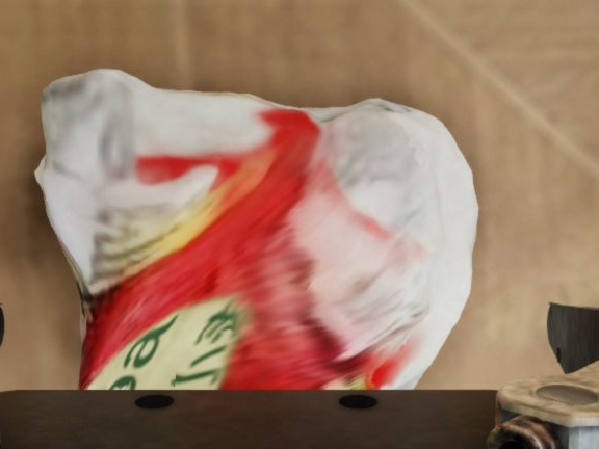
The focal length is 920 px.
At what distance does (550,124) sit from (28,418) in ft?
0.472

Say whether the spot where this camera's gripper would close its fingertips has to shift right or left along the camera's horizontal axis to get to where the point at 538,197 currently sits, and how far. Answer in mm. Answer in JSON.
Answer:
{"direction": "right", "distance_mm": 57}

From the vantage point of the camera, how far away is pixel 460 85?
198mm

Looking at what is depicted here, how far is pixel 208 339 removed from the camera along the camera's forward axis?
0.162 metres

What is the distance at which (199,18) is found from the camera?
0.196 metres

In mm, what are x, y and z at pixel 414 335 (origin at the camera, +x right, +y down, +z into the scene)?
(22, 21, 178)

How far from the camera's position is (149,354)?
162 millimetres

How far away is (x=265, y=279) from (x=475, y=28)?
0.247 feet

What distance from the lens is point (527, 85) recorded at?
198 mm

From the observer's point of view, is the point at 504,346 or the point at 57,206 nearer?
the point at 57,206

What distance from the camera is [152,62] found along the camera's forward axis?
0.197 metres

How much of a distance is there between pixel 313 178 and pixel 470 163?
0.048 meters

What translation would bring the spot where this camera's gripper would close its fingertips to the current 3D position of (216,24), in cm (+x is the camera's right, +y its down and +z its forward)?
(-1.3, -5.7, 1.0)

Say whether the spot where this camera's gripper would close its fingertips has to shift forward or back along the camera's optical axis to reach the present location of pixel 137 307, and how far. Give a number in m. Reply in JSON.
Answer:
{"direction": "back", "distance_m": 0.026}

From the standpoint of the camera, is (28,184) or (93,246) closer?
(93,246)

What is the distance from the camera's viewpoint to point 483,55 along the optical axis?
19.7 cm

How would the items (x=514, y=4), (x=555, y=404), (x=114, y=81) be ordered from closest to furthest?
(x=555, y=404) < (x=114, y=81) < (x=514, y=4)

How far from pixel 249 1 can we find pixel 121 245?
0.065 metres

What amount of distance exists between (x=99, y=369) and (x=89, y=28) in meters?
0.076

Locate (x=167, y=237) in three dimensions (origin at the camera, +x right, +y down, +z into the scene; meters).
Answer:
(-0.023, 0.002, 0.159)

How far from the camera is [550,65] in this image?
0.647 feet

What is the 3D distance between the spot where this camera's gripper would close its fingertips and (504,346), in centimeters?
5.6

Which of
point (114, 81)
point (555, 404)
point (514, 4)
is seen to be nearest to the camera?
point (555, 404)

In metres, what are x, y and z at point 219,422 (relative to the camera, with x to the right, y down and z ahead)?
(-0.007, 0.018, 0.085)

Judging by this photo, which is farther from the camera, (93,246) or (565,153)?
(565,153)

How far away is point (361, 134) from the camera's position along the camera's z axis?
16.9 centimetres

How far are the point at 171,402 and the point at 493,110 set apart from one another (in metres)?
0.128
